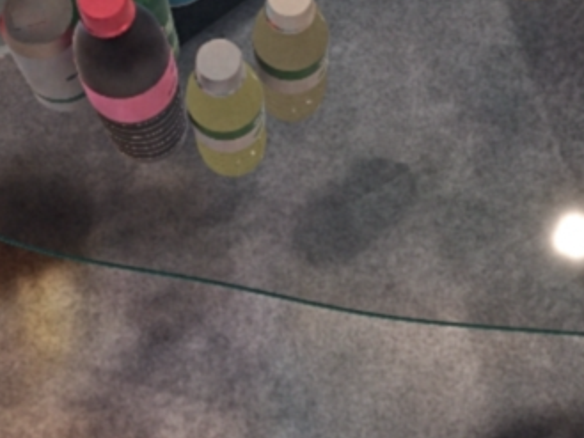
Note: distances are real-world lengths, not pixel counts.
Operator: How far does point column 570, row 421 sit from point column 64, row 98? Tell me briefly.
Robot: 0.63 meters
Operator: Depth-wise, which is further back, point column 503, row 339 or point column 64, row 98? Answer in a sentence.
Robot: The farther one is point column 503, row 339.
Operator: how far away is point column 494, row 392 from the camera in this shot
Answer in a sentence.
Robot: Point column 494, row 392 sits about 1.24 meters away.
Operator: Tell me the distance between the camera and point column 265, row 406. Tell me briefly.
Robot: Roughly 1.24 meters.
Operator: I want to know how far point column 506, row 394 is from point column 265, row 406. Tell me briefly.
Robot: About 0.24 meters apart.
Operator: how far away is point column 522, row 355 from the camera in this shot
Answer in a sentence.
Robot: The depth is 1.25 meters.
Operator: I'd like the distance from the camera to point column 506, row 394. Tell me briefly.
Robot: Looks like 1.24 meters.
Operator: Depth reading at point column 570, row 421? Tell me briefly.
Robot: Around 1.24 meters.
